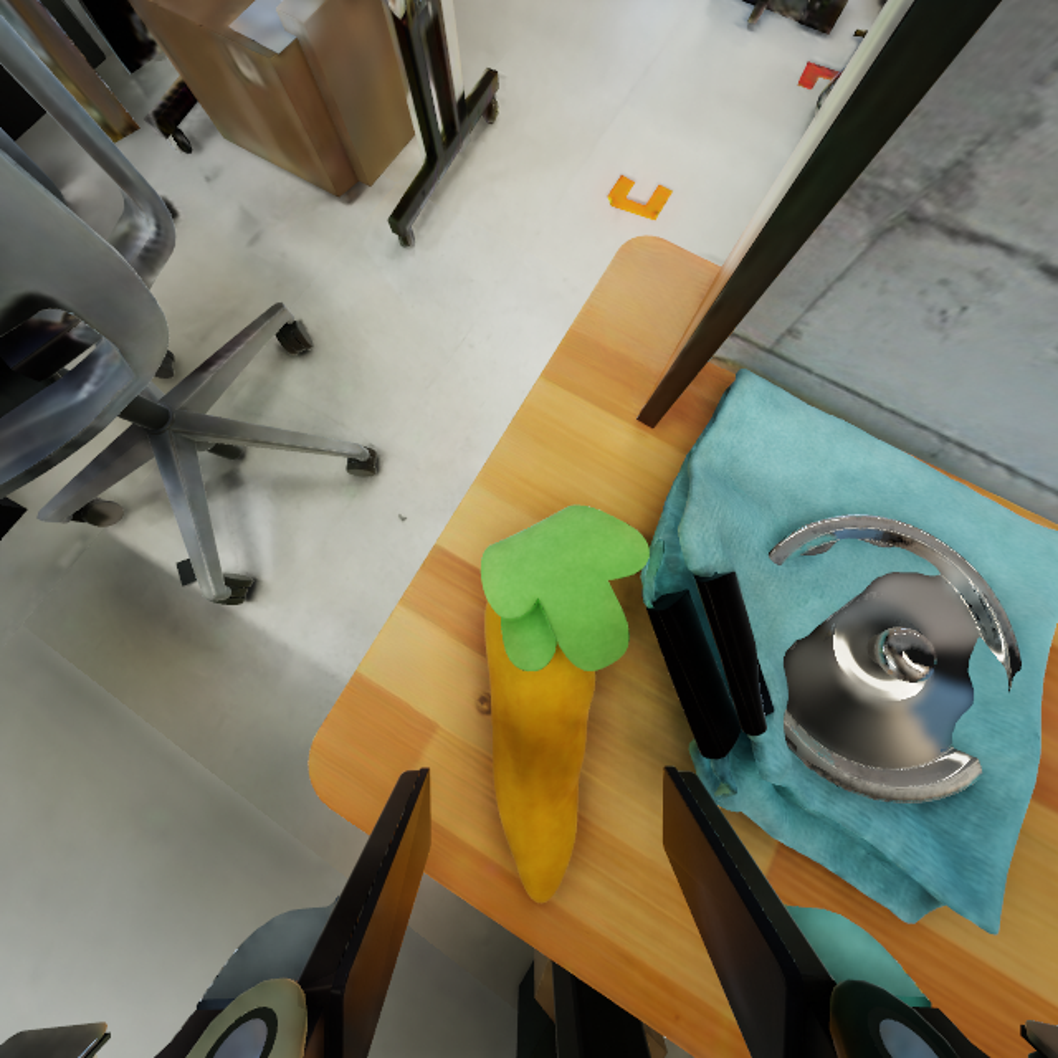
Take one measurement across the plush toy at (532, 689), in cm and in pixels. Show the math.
Physical size ≈ 11.0 cm
Edge pixels: (501, 822), (578, 504)
Apparent size = sqrt((578 - 501)^2 + (822 - 504)^2) = 327 px
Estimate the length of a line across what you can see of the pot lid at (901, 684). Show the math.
Physical size ≈ 9.8 cm
Edge pixels: (887, 517), (911, 803)
Apparent size = sqrt((911 - 887)^2 + (803 - 517)^2) = 287 px
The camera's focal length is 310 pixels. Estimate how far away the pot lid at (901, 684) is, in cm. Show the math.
Distance = focal length * physical size / apparent size = 310 * 9.8 / 287 = 10.6 cm
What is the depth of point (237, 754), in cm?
64.5
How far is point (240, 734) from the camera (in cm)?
65.1
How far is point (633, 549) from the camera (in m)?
0.090
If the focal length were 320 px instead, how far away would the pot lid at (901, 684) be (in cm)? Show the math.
Distance = focal length * physical size / apparent size = 320 * 9.8 / 287 = 10.9 cm
